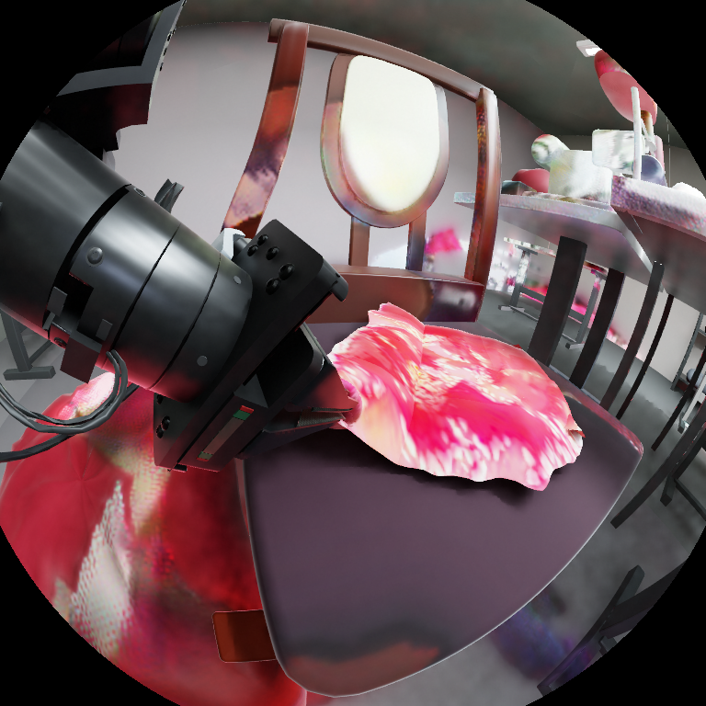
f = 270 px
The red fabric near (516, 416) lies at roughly 18.3 centimeters from the camera.
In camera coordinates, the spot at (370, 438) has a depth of 16.2 centimeters.
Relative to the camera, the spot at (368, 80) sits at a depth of 29.9 centimeters.
